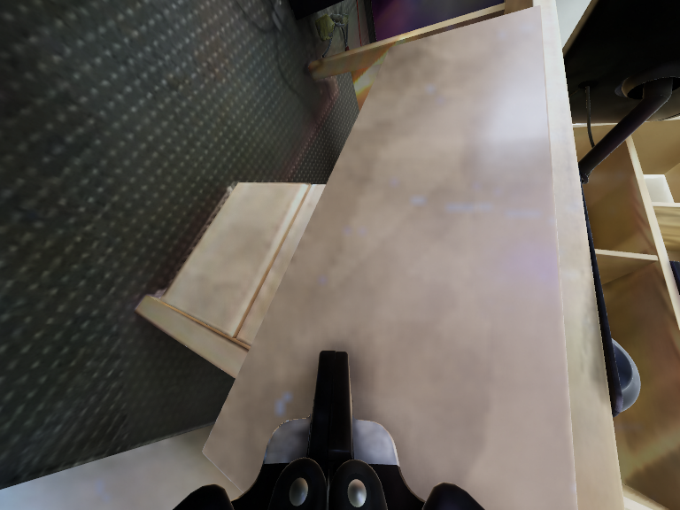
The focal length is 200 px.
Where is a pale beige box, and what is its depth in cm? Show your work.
Location: (220, 273)
Edges: (197, 319), (265, 182)
Span in pixels = sqrt((265 - 197)^2 + (319 - 182)^2) = 153 px
Actual span: about 39.3 cm
Distance from the camera = focal length * actual span / span in pixels = 200 * 39.3 / 153 = 51.4 cm
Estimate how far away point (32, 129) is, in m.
0.345
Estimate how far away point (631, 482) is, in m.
0.526
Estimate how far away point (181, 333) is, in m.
0.422
